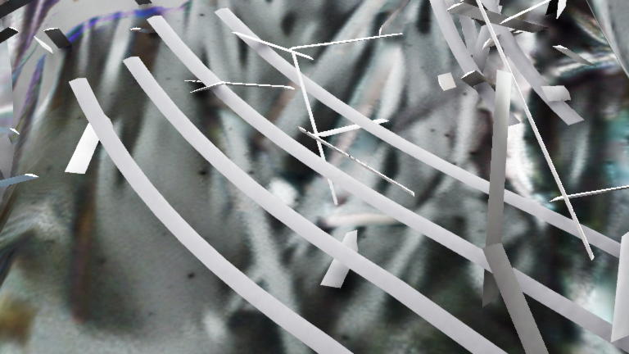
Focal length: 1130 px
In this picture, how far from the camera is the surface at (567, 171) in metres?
~0.491 meters

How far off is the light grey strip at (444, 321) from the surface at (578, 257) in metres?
~0.079 meters

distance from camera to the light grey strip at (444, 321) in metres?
~0.386 meters

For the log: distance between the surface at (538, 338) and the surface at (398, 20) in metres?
~0.259 meters

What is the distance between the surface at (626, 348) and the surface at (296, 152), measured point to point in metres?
~0.160 meters

